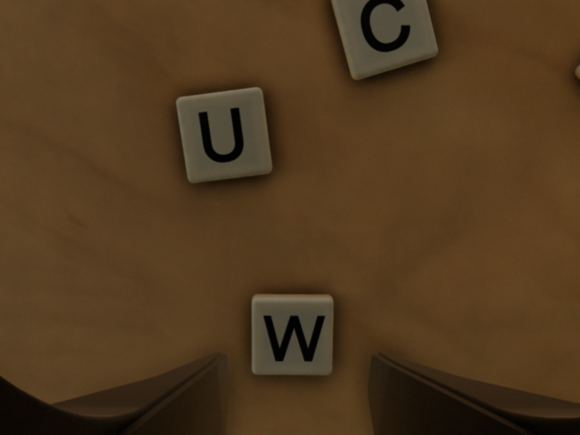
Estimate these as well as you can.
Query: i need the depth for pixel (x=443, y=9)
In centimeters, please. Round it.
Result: 13cm
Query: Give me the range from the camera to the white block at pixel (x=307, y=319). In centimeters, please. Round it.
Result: 13cm
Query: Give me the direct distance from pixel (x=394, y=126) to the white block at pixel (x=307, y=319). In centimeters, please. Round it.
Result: 5cm
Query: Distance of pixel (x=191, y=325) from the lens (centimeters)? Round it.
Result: 14cm
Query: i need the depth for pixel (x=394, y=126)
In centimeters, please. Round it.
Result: 13cm
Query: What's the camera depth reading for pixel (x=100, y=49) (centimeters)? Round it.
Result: 13cm
